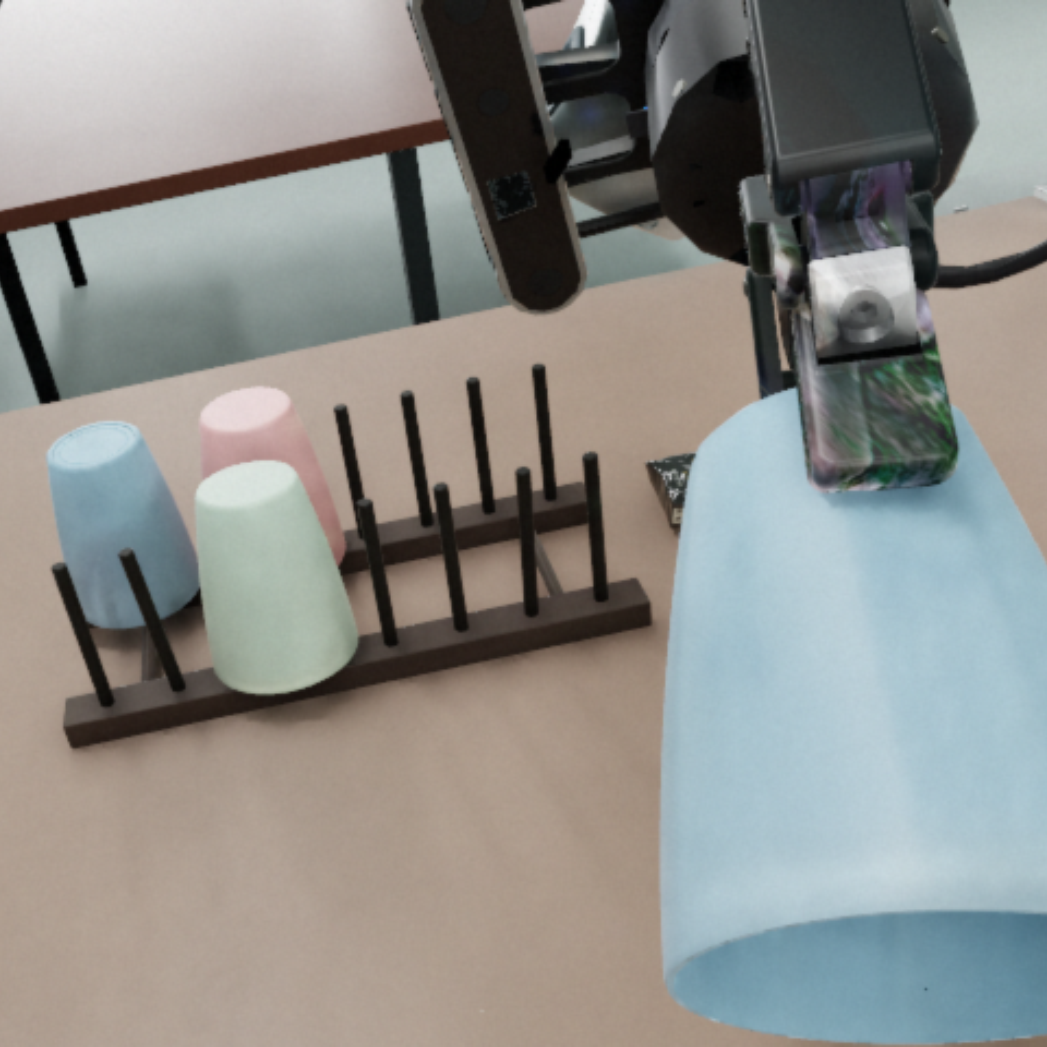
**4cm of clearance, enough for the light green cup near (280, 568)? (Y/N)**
N

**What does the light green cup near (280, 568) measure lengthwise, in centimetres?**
12.0cm

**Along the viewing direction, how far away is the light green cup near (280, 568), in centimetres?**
62.9cm

